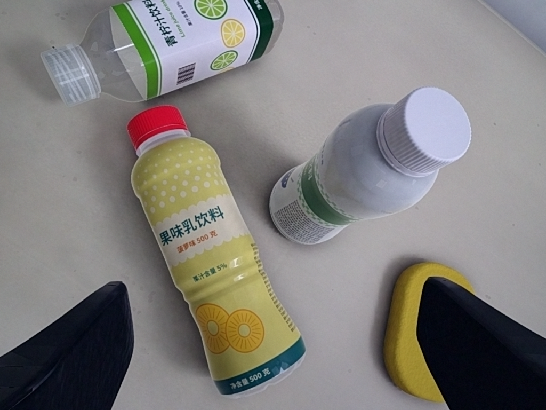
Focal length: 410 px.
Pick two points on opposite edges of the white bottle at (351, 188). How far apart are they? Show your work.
Real size ≈ 5.3 cm
Endpoints: (322, 144), (371, 218)
Size in the image = sqrt((371 - 322)^2 + (218 - 144)^2) = 89 px
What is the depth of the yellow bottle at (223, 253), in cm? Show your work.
Real size ≈ 5.8 cm
Endpoints: (171, 275), (254, 241)
Size in the image = sqrt((254 - 171)^2 + (275 - 241)^2) = 90 px
Depth = focal length * real size / size in the image = 410 * 5.8 / 90 = 26.4 cm
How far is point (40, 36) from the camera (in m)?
0.319
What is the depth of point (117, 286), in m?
0.112
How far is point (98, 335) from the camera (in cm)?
9.6
